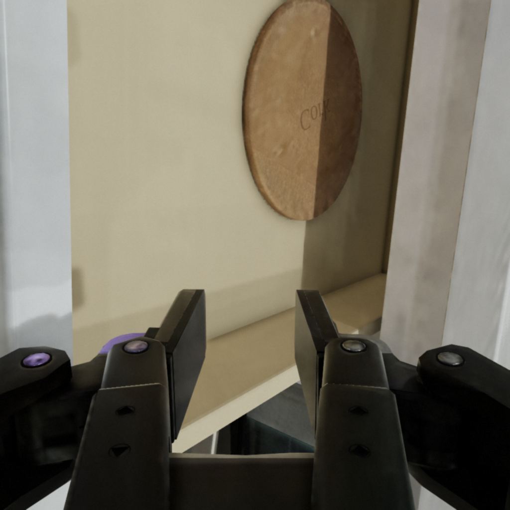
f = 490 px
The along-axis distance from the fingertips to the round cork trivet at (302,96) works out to 28.3 centimetres.
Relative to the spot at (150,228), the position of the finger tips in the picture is lower.
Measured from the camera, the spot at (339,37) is 43.2 centimetres away.
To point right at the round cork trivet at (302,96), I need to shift 4.0 centimetres right and 7.2 centimetres up.
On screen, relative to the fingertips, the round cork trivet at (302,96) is higher.
